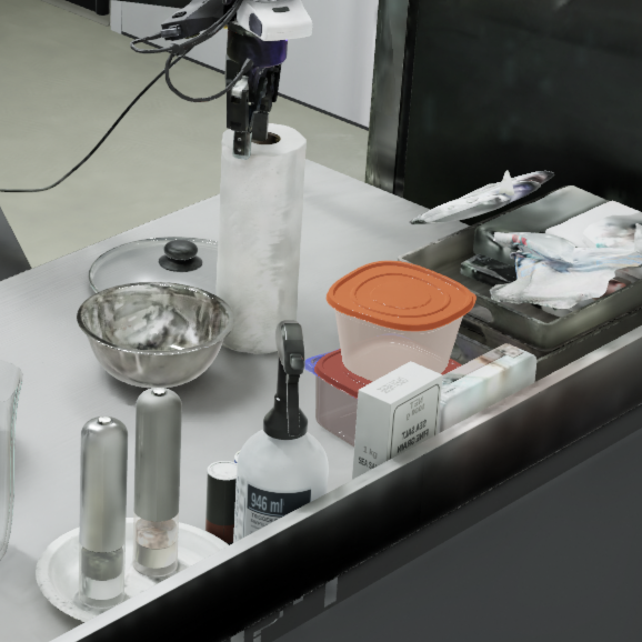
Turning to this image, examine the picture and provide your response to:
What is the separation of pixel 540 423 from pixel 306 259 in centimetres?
60.5

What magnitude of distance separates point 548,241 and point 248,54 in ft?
1.58

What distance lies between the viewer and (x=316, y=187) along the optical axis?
3778 mm

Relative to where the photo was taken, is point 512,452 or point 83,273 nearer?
point 512,452

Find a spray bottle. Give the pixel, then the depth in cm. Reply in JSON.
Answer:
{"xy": [272, 481], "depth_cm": 277.1}

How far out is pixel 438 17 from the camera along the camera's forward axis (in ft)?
12.10

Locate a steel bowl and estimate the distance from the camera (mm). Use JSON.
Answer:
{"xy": [122, 322], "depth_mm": 3289}

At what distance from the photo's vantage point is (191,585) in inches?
104.05

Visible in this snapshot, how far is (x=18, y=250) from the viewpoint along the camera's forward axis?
142.79 inches

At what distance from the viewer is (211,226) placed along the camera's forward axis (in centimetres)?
363.9

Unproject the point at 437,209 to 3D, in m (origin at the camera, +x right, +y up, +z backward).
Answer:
(0.152, 0.147, -3.363)

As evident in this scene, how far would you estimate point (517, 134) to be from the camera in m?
3.66

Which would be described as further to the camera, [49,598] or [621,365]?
[621,365]

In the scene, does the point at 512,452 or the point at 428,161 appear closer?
the point at 512,452

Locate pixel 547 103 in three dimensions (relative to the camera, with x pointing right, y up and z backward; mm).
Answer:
(318, 306, -3603)

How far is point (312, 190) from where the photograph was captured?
3766 mm

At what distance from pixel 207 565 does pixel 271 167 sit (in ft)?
2.25

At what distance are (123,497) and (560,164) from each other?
3.740 ft

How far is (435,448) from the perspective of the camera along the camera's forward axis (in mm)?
2908
